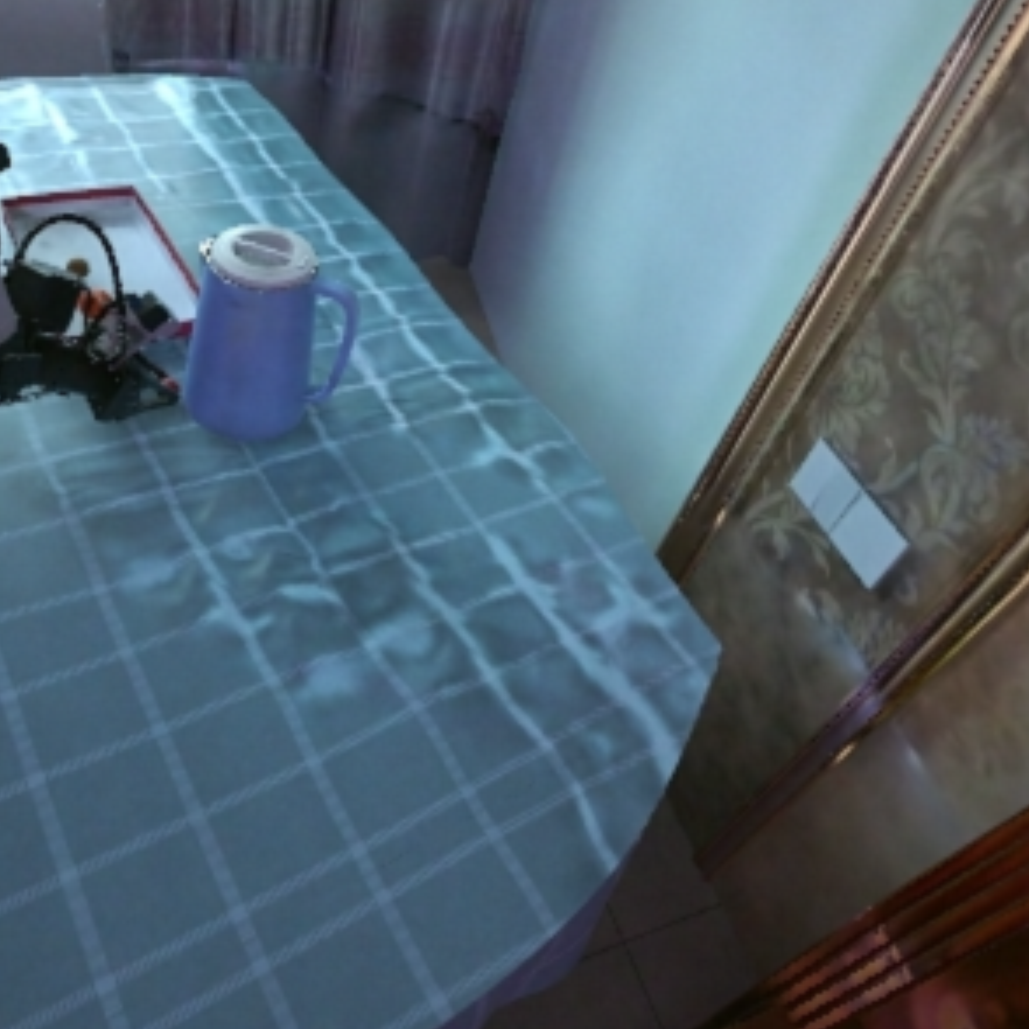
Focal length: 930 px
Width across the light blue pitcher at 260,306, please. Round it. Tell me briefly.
I'd say 0.18 meters.
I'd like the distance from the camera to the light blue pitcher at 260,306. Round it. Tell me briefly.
Close to 0.99 meters.
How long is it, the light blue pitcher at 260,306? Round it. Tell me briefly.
I make the light blue pitcher at 260,306 about 0.25 meters.
